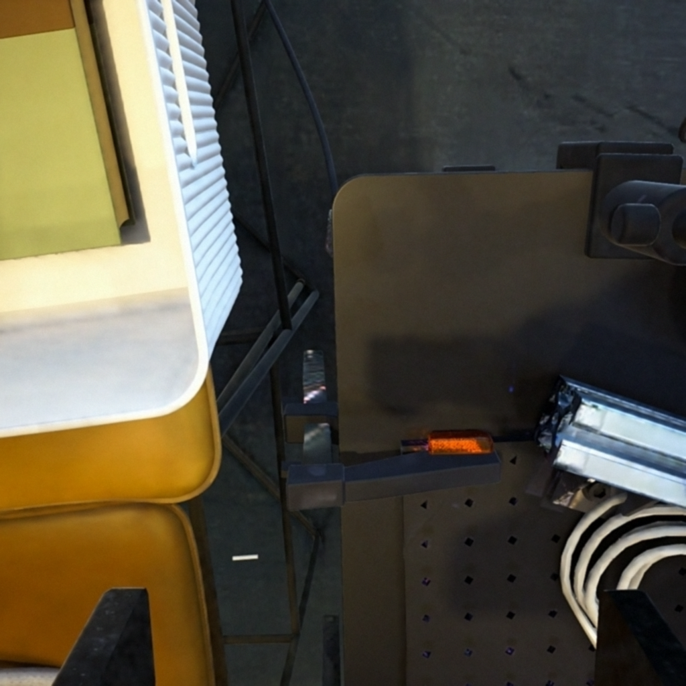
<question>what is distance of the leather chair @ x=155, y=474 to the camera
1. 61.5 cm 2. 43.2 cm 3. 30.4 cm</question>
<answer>2</answer>
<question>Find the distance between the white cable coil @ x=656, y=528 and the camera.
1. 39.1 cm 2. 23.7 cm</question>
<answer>1</answer>
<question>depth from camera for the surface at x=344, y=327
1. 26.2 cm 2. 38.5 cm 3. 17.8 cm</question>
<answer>2</answer>
